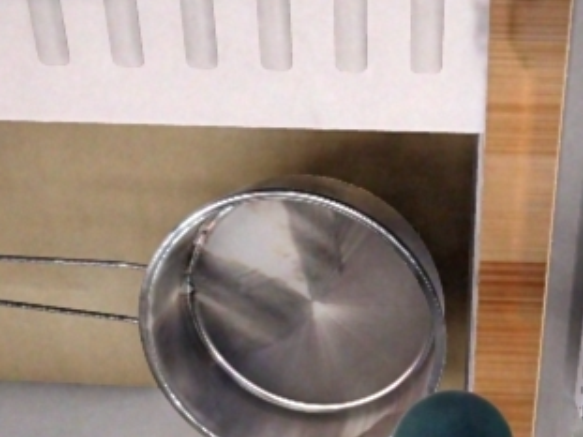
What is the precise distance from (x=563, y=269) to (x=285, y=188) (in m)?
0.085

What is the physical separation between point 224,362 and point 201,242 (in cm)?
4.6

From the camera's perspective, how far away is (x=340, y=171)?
306 mm

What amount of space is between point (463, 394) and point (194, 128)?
20.1 cm

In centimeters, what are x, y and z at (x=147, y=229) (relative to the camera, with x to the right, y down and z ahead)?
(-5.6, 0.5, 33.3)

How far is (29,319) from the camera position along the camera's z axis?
36.2 centimetres

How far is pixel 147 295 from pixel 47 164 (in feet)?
0.315

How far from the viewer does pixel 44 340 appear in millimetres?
365

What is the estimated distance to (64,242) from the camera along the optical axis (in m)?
0.344

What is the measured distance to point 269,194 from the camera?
0.790ft

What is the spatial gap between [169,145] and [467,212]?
11.5cm

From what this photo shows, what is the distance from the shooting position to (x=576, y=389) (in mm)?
206

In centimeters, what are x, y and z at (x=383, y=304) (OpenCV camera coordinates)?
(3.2, 3.0, 27.6)

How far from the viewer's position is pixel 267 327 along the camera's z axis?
29.0 cm

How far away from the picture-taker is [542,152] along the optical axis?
0.196 m

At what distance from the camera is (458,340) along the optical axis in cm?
32.1

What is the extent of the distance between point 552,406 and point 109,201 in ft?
0.635

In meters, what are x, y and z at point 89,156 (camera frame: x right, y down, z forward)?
(-0.075, -0.023, 0.327)
